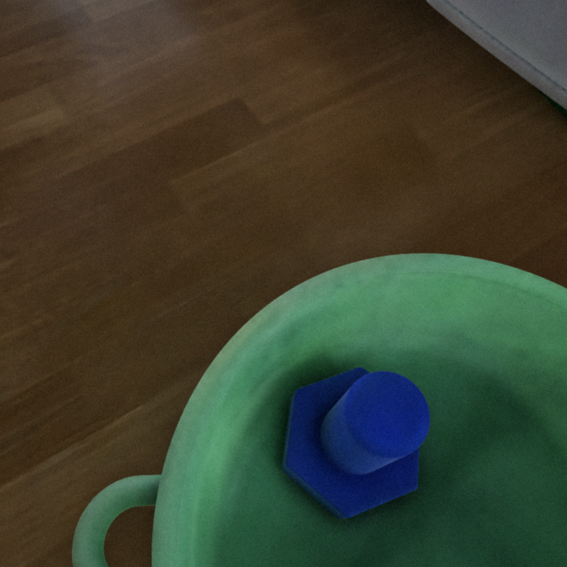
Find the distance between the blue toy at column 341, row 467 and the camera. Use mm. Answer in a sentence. Measured from the camera, the blue toy at column 341, row 467 is 174 mm away.
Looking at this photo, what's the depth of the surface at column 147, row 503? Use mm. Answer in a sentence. Looking through the camera, the surface at column 147, row 503 is about 145 mm away.
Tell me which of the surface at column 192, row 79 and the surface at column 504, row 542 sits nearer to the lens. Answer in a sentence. Between the surface at column 192, row 79 and the surface at column 504, row 542, the one more in the foreground is the surface at column 504, row 542.
